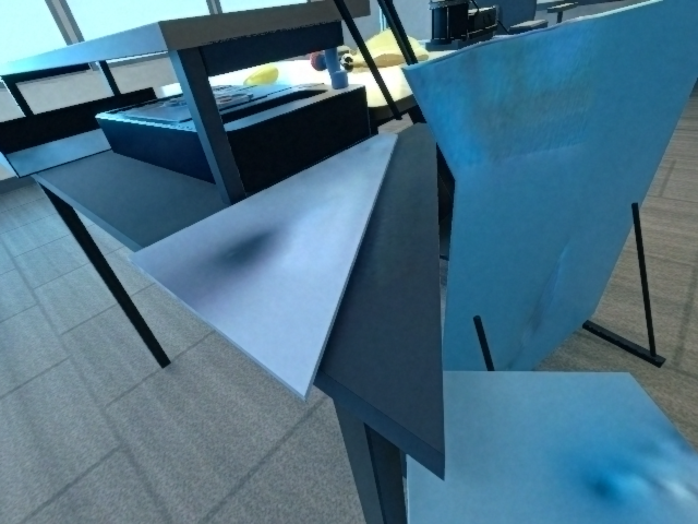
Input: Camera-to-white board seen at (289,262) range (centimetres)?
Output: 21.1
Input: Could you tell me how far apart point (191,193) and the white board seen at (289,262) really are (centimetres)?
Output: 18.6
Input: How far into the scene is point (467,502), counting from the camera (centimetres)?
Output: 12.9
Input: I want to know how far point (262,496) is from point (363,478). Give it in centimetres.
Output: 64.2
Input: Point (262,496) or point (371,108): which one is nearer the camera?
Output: point (371,108)
